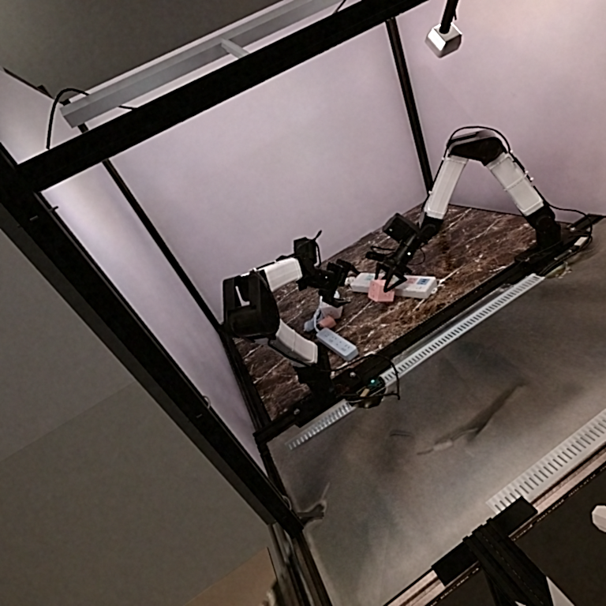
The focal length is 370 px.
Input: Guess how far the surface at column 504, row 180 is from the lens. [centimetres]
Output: 98.9 cm.
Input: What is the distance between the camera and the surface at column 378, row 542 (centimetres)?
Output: 64.3 cm.
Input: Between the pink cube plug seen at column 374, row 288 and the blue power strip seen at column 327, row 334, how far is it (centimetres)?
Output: 21.1 cm.
